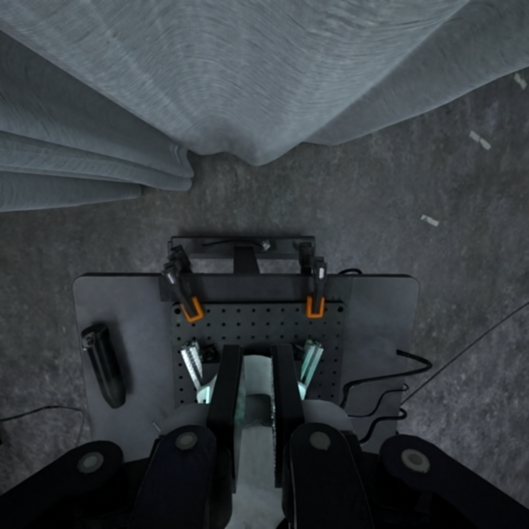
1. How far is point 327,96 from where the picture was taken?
about 33.9 cm
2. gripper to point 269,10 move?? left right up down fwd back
right by 0.5 cm / up by 18.2 cm / forward by 16.1 cm
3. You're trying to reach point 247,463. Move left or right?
left
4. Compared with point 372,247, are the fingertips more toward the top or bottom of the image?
bottom
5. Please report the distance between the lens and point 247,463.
about 34.3 cm
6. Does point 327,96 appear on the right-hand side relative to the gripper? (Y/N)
Y
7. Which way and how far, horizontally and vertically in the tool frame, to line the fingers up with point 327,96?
right by 7.1 cm / up by 15.5 cm
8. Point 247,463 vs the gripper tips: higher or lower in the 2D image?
lower
